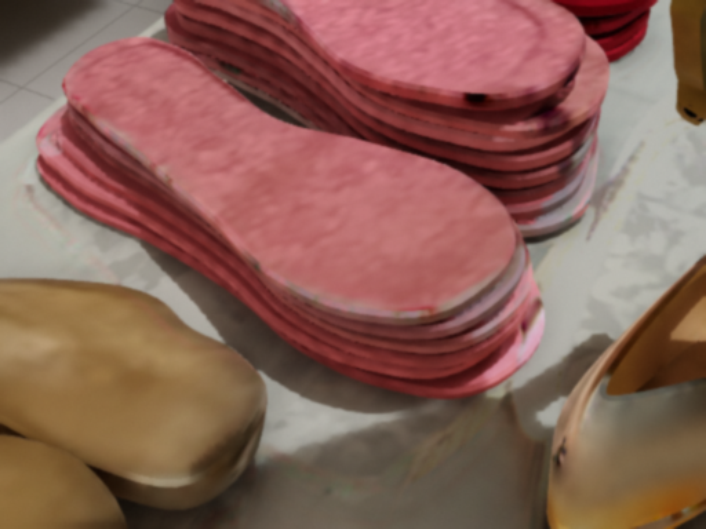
How far does the surface at (451,528) sit from the surface at (549,313)?
94 millimetres

Find the real distance, not the image one, between the surface at (308,349) and the surface at (499,336).
72 millimetres

Is it the surface at (308,349) or the surface at (451,528) that's closer to the camera?
The surface at (451,528)

So how far away from us is the surface at (549,313) in this picture?
294 millimetres

